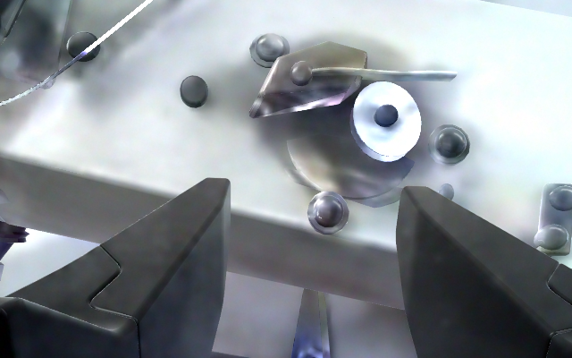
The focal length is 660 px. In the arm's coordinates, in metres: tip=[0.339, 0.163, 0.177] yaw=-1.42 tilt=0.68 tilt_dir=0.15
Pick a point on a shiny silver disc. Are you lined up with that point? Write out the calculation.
Shiny silver disc: pixel (370, 136)
Where the gripper would land if lowered straight down: (289, 274)
Offset right in the picture ≈ 0.018 m
Offset up in the picture ≈ 0.031 m
Picture right, in the arm's axes = (cos(yaw), sin(yaw)) = (cos(-1.42), sin(-1.42)) = (0.150, -0.989)
Picture up, in the arm's axes = (-sin(yaw), cos(yaw)) = (0.989, 0.150)
Move = offset right * picture right + offset up * picture up = 0.018 * (0.150, -0.989) + 0.031 * (0.989, 0.150) = (0.033, -0.013) m
Goal = tip + move = (0.339, 0.163) + (0.033, -0.013) = (0.372, 0.150) m
Distance to move = sqrt(0.033^2 + (-0.013)^2) = 0.035 m
Lined up (within 0.02 m)? 0.035 >= 0.02, so no
